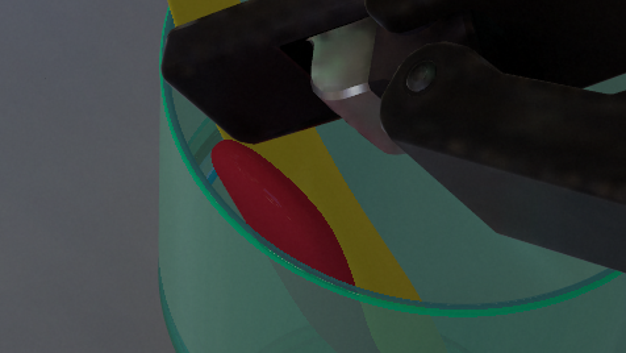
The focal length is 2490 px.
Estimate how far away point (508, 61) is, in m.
0.319
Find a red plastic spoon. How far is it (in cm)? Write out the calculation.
Pixel: (258, 192)
Endpoints: (211, 152), (352, 274)
Apparent span = sqrt((352 - 211)^2 + (274 - 152)^2) = 186 px
Real span: about 2.8 cm
Depth = focal length * real span / apparent span = 2490 * 2.8 / 186 = 37.5 cm
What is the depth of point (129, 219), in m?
0.519
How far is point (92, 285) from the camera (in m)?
0.509
